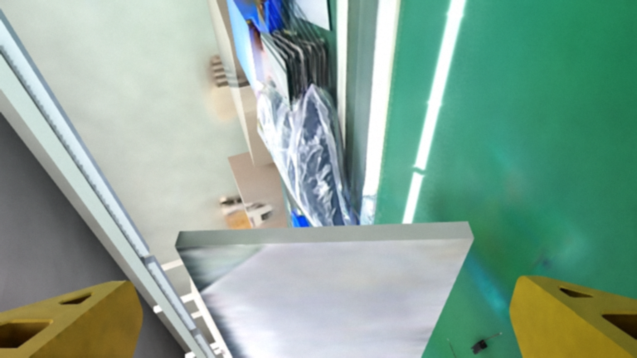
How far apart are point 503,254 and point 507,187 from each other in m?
0.078

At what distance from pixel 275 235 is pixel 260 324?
50 millimetres

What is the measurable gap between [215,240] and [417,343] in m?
0.094

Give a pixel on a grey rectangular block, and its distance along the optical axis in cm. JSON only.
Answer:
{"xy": [371, 310], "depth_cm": 12.5}

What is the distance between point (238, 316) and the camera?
128 millimetres

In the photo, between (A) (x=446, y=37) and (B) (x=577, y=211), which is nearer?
(B) (x=577, y=211)

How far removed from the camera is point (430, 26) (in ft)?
1.289

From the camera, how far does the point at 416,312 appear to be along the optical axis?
0.415 ft

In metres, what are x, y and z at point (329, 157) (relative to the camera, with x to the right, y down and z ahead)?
(0.022, -0.042, 0.742)

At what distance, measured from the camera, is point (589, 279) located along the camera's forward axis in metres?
0.296

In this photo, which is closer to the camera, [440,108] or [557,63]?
[557,63]

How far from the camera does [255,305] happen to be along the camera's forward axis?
0.400 ft

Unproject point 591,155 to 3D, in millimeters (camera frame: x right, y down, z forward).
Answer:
(194, -17, 265)

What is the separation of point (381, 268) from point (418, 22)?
375mm

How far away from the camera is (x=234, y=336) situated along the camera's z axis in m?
0.140

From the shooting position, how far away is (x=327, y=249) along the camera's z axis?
10.0cm

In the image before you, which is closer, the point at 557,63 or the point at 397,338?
the point at 397,338

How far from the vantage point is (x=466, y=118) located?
38.1 cm
